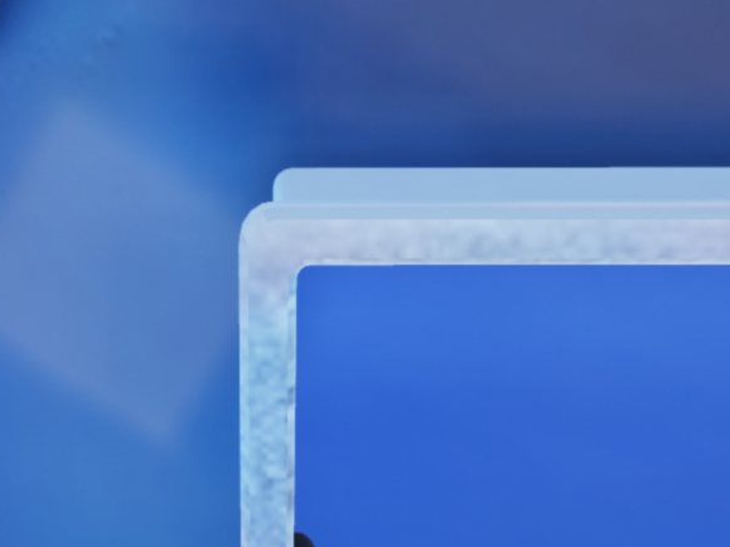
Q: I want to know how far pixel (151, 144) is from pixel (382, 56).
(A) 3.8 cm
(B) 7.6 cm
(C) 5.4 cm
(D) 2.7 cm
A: (A)
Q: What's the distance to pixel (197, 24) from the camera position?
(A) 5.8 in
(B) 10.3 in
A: (A)
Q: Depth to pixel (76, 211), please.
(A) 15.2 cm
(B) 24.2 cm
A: (A)
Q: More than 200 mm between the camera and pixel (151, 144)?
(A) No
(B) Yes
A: (A)
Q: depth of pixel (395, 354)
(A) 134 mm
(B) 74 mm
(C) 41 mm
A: (A)
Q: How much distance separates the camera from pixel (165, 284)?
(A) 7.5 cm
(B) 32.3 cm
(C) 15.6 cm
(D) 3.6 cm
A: (C)
